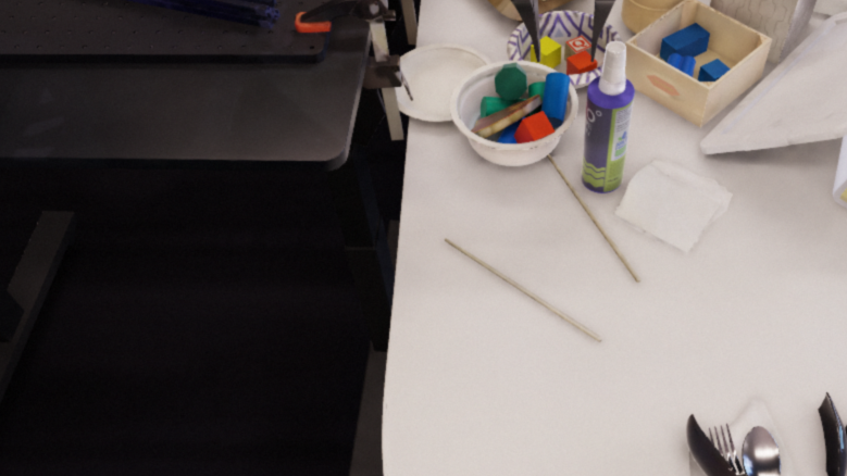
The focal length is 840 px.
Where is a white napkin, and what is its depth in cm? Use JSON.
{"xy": [677, 204], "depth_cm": 97.3}
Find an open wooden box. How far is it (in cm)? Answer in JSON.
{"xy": [735, 40], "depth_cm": 109.3}
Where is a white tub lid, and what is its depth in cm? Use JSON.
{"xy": [809, 102], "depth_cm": 96.5}
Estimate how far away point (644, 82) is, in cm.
107.6
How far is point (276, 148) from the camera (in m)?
0.849
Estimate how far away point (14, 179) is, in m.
2.070
